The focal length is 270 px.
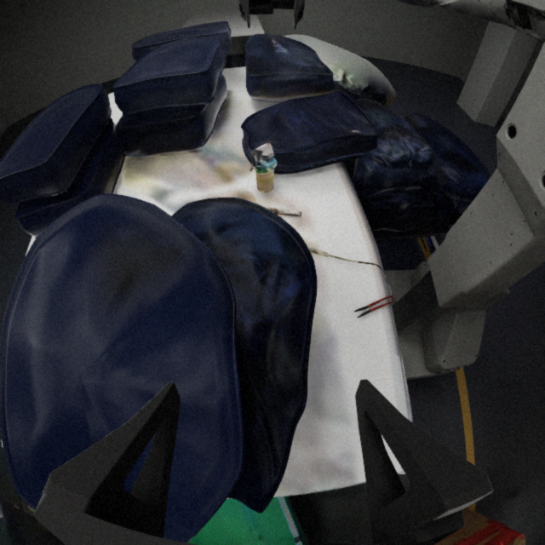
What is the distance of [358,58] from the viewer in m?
1.092

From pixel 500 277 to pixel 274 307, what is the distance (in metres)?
0.541

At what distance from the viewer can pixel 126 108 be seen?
652 millimetres

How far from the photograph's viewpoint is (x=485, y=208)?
470 millimetres

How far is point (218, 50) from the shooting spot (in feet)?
2.368

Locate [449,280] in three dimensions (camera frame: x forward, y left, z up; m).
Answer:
(0.633, -0.480, -0.022)

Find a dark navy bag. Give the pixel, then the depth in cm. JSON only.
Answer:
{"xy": [401, 201], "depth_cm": 74.7}

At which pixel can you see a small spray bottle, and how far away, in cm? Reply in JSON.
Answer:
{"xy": [266, 182], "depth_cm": 69.2}

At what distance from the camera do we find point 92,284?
0.270 meters

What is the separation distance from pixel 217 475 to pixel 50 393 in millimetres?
214

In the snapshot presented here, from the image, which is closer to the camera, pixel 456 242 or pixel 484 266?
pixel 484 266

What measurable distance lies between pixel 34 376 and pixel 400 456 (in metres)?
0.375

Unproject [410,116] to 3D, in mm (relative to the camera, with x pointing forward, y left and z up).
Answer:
(1101, -701, 792)

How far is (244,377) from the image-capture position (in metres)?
0.290

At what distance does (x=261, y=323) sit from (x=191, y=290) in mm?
103

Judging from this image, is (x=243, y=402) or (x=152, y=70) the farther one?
(x=152, y=70)

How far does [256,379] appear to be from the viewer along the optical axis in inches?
11.30

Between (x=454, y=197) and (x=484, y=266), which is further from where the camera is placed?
(x=454, y=197)

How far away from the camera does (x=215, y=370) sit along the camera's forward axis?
0.706ft
